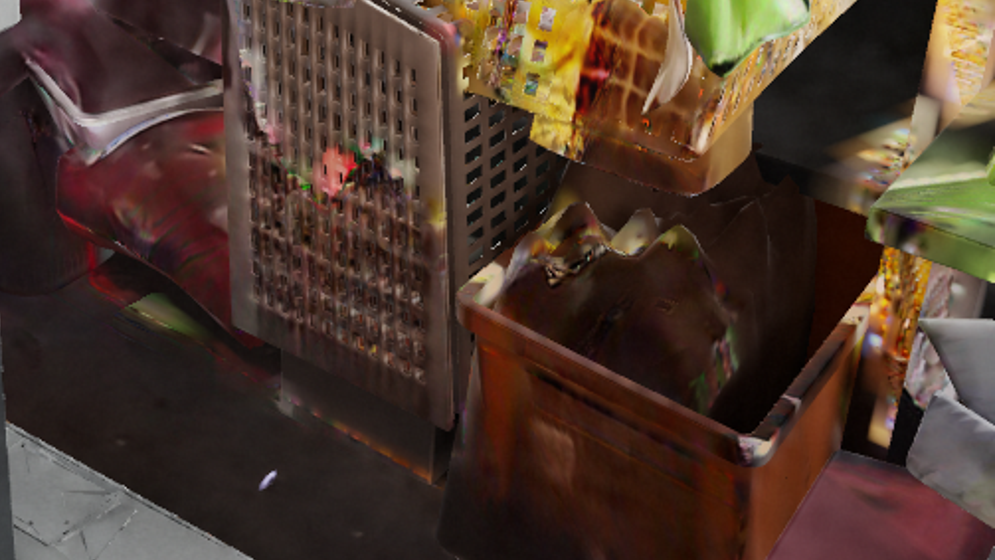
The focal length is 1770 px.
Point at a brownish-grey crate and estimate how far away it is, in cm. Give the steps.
Pixel: (325, 123)
Opposite edges: (223, 115), (515, 239)
Size in pixels = √((515 - 223)² + (239 - 115)²) = 317 px
Real size ≈ 31.8 cm
Distance from the camera = focal length × real size / size in pixels = 1770 × 31.8 / 317 = 177.6 cm
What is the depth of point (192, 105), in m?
2.062
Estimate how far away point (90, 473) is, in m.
1.584
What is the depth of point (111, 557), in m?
1.490
